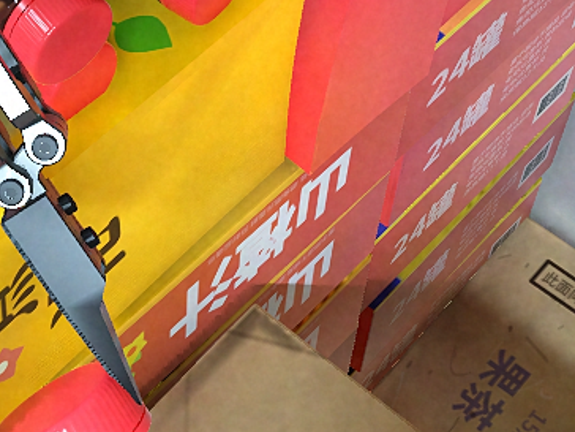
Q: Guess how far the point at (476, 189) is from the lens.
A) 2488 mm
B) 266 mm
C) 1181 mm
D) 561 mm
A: C
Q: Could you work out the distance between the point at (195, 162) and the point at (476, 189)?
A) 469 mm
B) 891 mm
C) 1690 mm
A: A
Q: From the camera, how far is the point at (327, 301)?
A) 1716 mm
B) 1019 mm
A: B
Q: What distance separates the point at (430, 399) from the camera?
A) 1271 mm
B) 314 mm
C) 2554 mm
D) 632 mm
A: A
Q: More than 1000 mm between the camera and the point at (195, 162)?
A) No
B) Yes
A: A
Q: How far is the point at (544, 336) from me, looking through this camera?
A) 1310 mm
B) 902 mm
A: A
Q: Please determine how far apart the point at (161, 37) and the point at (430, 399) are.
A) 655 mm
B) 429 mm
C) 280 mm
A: A
